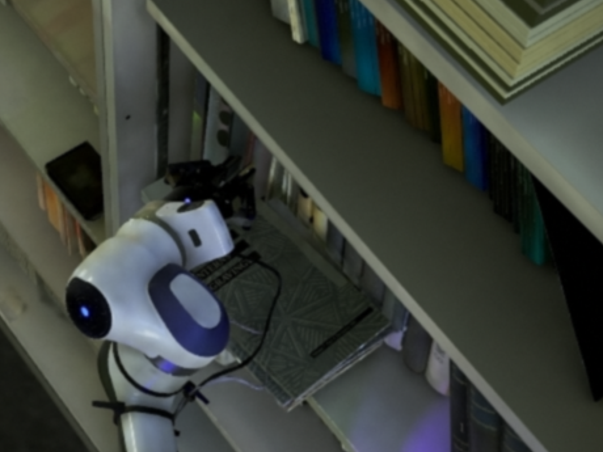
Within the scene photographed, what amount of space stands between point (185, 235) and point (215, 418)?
636mm

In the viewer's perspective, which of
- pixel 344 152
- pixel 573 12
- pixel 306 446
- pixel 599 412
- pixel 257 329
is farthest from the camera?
pixel 306 446

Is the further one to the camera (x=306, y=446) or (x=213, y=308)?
(x=306, y=446)

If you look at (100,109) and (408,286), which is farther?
(100,109)

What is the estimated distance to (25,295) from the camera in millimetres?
2992

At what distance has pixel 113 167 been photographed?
1.77m

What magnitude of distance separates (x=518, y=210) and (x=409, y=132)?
0.510 feet

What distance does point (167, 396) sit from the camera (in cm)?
152.9

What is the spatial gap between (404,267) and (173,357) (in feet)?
0.93

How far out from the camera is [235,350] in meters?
1.65

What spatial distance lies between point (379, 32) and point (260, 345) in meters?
0.41

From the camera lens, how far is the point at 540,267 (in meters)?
1.37

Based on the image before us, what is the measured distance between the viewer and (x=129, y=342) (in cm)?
145.8

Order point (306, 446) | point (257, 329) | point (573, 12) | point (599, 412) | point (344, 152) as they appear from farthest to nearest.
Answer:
point (306, 446)
point (257, 329)
point (344, 152)
point (599, 412)
point (573, 12)

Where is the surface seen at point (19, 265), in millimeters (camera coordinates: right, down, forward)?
(-638, 89, 3032)

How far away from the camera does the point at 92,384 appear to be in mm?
2891

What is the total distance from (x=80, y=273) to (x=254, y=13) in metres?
0.35

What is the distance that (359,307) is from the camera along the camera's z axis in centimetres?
170.2

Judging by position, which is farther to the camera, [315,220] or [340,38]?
[315,220]

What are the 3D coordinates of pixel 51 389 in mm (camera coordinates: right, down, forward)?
(-538, 353, 2895)

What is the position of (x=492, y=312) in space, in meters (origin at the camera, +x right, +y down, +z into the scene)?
(0.189, 0.086, 1.339)

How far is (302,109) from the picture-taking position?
145.0cm

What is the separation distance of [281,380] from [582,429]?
0.46 m
